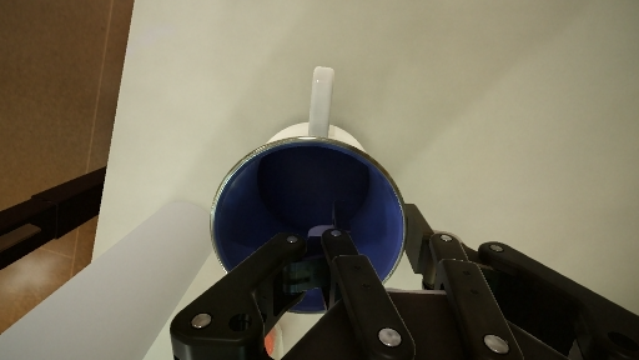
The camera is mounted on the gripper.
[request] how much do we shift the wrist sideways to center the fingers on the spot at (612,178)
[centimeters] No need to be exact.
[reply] Right: 19 centimeters
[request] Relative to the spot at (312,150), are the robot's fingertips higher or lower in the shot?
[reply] Lower
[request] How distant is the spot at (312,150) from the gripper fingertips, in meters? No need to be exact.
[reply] 0.07 meters
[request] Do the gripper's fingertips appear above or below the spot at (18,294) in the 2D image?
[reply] Above
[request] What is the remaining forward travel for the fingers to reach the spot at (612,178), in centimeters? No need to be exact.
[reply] 6 centimeters
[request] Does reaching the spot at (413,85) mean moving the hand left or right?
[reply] Right
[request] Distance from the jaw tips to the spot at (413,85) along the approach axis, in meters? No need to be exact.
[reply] 0.06 meters
